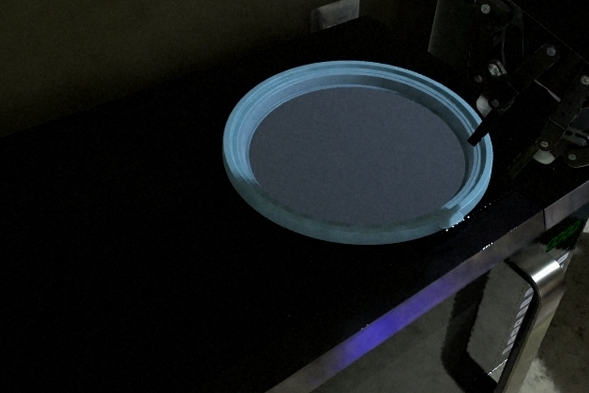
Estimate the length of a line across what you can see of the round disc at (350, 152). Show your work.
Real size ≈ 21.9 cm
Edges: (222, 152), (492, 152)
Size in the image = 492 - 222 = 270 px
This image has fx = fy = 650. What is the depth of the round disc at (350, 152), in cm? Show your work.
Depth = focal length * real size / size in the image = 650 * 21.9 / 270 = 52.7 cm
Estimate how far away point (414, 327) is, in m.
0.457
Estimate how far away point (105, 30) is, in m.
0.605
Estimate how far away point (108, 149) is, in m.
0.530
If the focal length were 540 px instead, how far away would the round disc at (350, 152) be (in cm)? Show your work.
Depth = focal length * real size / size in the image = 540 * 21.9 / 270 = 43.8 cm
